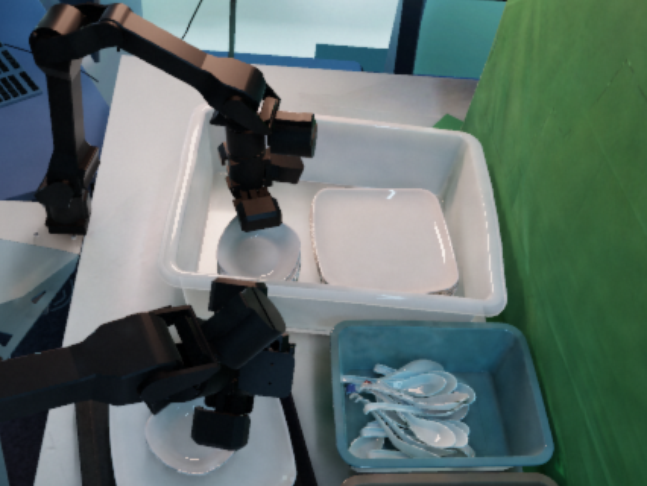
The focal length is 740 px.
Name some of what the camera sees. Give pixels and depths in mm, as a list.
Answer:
- white spoon (453, 398): 1093 mm

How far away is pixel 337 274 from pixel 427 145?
308 mm

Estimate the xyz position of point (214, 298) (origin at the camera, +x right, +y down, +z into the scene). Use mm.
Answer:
(-121, 62, 832)

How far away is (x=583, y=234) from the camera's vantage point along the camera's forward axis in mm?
979

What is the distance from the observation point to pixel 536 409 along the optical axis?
1052 mm

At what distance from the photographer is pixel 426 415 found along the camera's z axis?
3.546ft

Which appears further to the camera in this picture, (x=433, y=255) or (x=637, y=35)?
(x=433, y=255)

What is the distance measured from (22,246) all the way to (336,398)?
0.60 metres

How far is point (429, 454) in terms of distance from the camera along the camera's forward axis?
3.387ft

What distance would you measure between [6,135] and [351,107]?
0.75 meters

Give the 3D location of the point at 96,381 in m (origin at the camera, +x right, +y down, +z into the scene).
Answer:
(-0.194, 0.119, 0.643)

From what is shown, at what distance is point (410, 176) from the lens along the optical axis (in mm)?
1396

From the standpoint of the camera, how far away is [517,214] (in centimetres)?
121.2

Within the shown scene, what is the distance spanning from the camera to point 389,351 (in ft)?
3.75

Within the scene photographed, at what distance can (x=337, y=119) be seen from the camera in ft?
4.32

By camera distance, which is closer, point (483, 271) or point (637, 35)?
point (637, 35)

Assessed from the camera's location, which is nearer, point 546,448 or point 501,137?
point 546,448

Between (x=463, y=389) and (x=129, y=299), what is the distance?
54.4 centimetres
